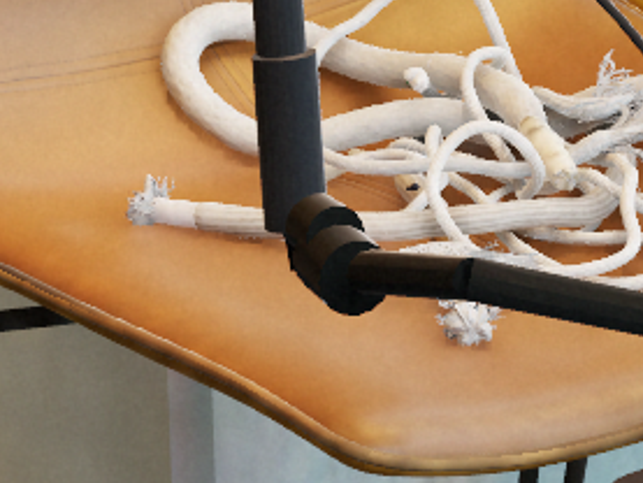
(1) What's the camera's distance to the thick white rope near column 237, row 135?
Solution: 234 cm
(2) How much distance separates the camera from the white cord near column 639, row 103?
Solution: 230 cm
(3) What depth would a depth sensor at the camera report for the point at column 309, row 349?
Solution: 207 cm
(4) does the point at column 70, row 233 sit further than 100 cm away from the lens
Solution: yep
